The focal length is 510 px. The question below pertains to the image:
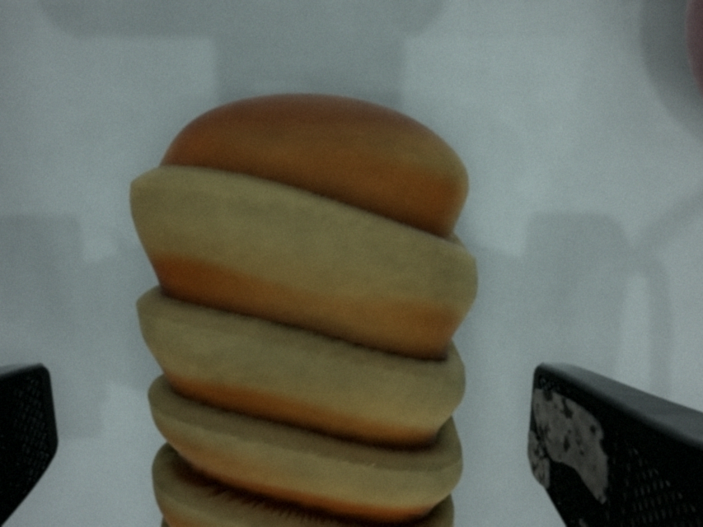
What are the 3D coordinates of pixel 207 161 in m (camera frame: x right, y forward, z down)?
(-0.023, 0.079, -0.016)

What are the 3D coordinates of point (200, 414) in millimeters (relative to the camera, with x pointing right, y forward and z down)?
(-25, 85, 25)

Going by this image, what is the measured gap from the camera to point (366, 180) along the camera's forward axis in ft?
0.254

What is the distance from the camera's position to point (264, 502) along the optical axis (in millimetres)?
87

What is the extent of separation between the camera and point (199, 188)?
0.074 m

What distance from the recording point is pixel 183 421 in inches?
3.32

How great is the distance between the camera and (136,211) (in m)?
0.082

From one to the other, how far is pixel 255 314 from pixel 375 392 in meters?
0.023

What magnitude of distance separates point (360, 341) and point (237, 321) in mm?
20

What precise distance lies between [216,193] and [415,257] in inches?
1.23

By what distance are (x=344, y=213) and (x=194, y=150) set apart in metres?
0.027

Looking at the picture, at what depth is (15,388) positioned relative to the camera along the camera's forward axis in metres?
0.093

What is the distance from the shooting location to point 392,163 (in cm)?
7.8

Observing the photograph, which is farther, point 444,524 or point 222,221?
point 444,524

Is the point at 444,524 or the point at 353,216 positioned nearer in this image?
the point at 353,216

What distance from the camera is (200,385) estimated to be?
8.5 centimetres
